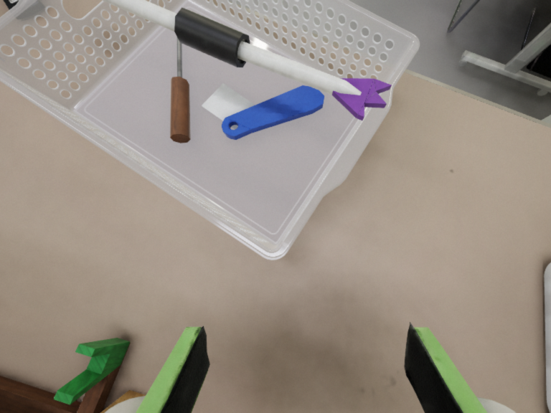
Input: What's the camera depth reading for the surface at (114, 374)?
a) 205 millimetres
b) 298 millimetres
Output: a)
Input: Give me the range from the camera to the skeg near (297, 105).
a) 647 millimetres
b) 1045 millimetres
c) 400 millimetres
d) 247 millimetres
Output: d)
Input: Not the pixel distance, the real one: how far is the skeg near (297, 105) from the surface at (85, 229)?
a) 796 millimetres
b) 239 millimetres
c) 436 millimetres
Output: b)
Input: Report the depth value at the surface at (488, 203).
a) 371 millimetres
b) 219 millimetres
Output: b)
